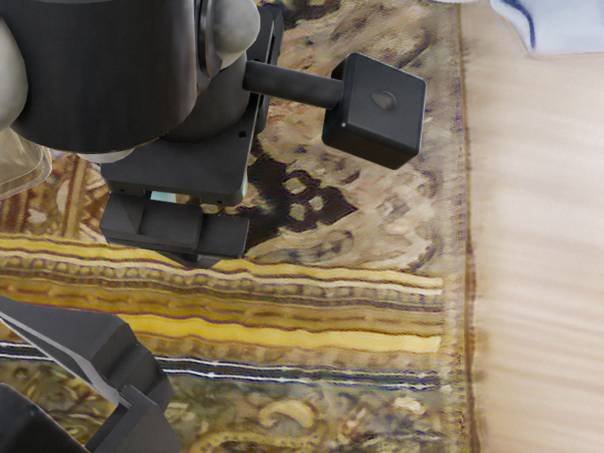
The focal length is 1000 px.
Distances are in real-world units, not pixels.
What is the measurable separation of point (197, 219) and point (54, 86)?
0.598 ft

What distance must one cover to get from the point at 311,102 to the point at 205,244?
0.271 ft

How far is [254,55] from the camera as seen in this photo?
0.48 m

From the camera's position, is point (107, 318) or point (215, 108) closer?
point (107, 318)

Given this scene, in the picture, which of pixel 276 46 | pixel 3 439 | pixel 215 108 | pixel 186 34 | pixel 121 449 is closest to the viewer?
pixel 3 439

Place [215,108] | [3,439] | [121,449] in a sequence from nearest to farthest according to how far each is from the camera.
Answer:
[3,439], [121,449], [215,108]

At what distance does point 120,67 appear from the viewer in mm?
289

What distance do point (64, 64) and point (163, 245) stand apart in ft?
0.62

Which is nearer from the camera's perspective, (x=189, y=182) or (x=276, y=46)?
(x=189, y=182)

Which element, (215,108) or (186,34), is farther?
(215,108)

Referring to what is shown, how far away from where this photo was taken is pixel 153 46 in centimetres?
29.2

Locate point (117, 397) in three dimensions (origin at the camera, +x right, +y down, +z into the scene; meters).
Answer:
(-0.073, 0.068, 0.397)

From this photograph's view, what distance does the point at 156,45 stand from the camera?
0.29 metres

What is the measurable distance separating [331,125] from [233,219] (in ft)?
0.22

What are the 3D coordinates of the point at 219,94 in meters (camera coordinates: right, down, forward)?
(-0.035, -0.057, 0.434)

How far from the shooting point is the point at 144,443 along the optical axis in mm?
372

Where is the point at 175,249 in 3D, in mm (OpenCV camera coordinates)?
(-59, 11, 469)

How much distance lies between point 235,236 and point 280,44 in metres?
0.11

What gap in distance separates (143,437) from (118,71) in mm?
145

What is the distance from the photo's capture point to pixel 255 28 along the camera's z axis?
364 millimetres

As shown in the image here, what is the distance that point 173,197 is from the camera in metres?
0.52

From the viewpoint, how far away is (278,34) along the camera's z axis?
0.51 metres

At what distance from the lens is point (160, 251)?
1.657 ft
